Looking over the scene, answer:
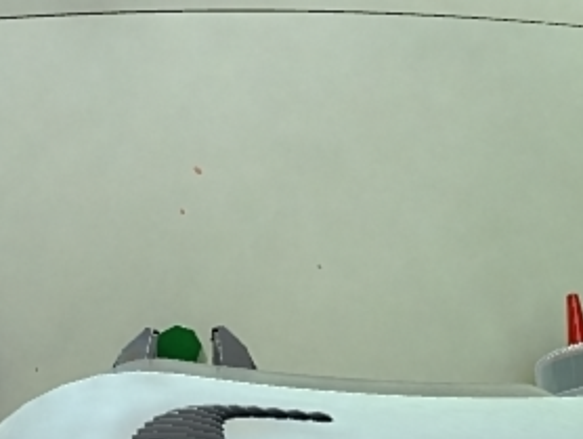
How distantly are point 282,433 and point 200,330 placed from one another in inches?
7.92

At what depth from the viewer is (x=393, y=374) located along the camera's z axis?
21.5 cm

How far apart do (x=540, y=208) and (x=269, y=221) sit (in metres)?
0.13

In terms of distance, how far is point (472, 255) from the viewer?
9.66 inches

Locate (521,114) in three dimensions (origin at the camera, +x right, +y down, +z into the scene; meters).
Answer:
(0.125, -0.052, 0.293)

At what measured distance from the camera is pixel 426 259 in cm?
24.2

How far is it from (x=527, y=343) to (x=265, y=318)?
0.360 ft

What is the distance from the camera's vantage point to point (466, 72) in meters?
0.30

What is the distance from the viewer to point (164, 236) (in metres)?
0.23

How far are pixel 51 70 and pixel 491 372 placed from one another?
0.25 meters

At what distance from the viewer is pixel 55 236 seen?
8.91 inches

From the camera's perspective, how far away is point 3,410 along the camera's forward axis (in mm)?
186

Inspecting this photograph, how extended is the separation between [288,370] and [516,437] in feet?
0.64

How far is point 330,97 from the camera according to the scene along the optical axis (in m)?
0.28

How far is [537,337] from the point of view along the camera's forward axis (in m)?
0.23

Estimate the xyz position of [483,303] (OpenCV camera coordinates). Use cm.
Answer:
(8.1, 3.6, 23.4)

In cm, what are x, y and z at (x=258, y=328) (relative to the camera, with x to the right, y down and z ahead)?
(-1.2, 4.2, 21.8)
